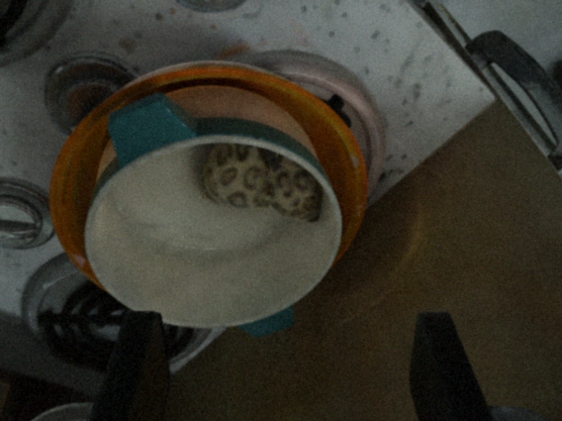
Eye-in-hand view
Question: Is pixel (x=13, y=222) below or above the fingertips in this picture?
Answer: Above

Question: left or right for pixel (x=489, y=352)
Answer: Right

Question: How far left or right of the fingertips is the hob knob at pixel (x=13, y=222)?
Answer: Left 0.161 m

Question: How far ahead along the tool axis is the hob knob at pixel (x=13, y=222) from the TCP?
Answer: About 0.204 m

